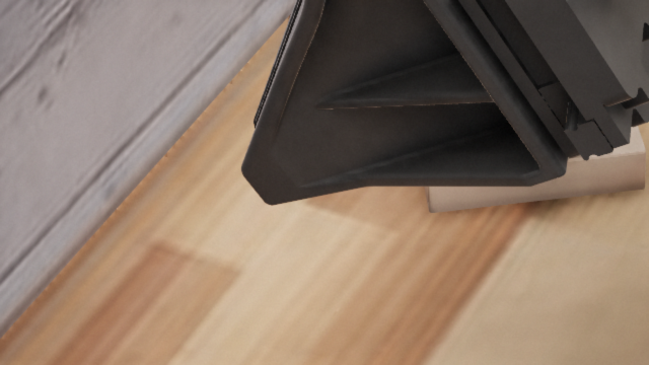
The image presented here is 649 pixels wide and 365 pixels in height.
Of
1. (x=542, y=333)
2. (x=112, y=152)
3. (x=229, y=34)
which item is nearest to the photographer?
(x=542, y=333)

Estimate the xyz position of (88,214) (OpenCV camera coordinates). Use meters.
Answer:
(-0.064, 0.009, 0.595)

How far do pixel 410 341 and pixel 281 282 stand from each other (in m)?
0.041

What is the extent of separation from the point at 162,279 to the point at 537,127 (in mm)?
172

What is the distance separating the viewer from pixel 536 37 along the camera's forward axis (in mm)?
414

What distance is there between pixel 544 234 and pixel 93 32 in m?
0.131

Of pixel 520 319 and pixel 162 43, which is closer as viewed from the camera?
pixel 520 319

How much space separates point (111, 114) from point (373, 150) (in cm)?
13.5

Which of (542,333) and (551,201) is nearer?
(542,333)

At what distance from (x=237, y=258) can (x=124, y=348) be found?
43 millimetres

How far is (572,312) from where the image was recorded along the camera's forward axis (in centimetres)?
56.4

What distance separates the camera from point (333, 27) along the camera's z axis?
0.453 meters

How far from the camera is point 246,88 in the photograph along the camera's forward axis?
2.116ft

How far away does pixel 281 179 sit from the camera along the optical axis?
0.489 metres

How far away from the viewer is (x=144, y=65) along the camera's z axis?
60.0cm

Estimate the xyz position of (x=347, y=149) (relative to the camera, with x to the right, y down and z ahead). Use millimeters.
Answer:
(5, -7, 477)

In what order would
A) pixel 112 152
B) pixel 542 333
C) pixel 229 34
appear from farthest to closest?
pixel 229 34 > pixel 112 152 > pixel 542 333

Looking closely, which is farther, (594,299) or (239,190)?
(239,190)

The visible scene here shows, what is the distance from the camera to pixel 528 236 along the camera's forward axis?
58.8cm

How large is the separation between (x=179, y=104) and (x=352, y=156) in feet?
0.506

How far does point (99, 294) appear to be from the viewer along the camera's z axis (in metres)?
0.582

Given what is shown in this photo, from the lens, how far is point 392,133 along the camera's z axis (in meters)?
0.471

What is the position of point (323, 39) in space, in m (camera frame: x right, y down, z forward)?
(0.000, -0.030, 0.455)
